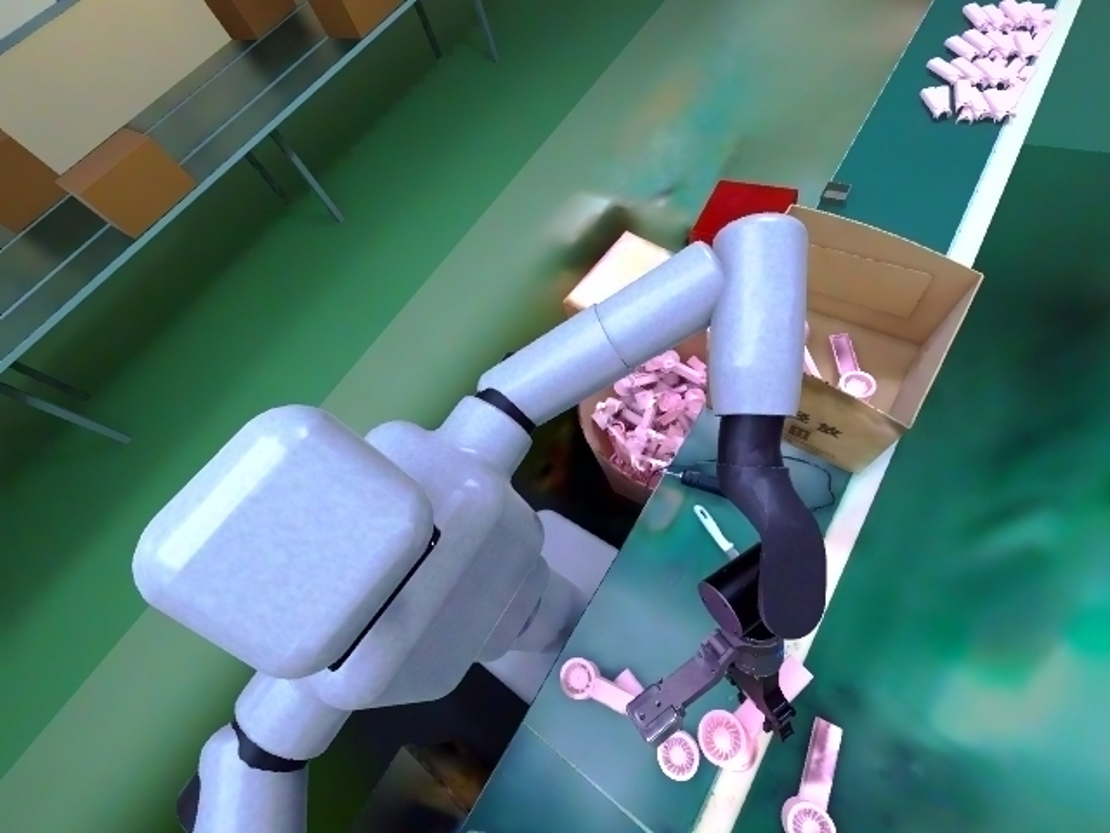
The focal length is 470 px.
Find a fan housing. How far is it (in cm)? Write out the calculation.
Location: (737, 748)
Edge pixels: (699, 728), (755, 738)
Span in the image = √((755 - 699)² + (738 - 728)²) = 57 px
True span ≈ 6.8 cm
Distance from the camera = focal length · true span / span in the image = 470 · 6.8 / 57 = 56.1 cm
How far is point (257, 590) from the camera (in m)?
0.273
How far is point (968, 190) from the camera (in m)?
1.097
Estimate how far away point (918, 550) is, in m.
0.794
